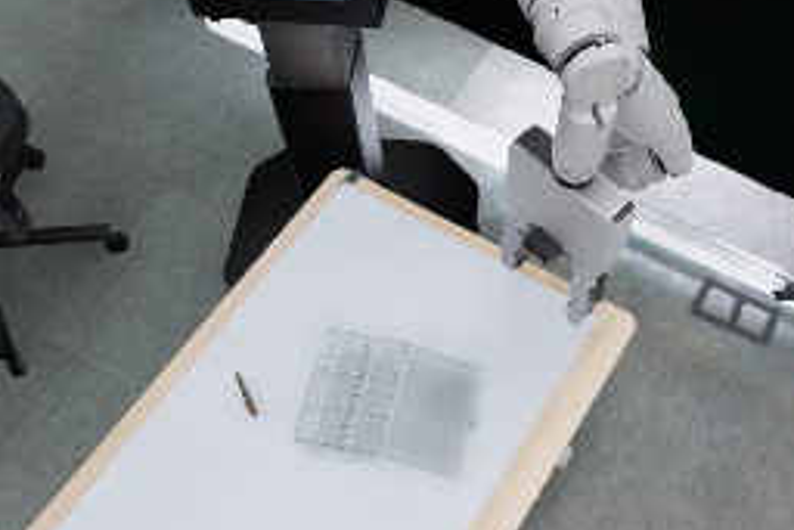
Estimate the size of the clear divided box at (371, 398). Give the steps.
Actual size ~ 25.4 cm
Edges: (310, 386), (477, 420)
Size in the image = sqrt((477 - 310)**2 + (420 - 386)**2) = 170 px
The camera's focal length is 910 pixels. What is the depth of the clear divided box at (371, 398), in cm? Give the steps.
Depth = focal length * actual size / size in the image = 910 * 25.4 / 170 = 136.0 cm
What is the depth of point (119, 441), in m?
1.363
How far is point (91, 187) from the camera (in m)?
2.338
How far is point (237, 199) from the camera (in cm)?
232.1
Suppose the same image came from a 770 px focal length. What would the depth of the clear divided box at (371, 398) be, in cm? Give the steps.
Depth = focal length * actual size / size in the image = 770 * 25.4 / 170 = 115.0 cm
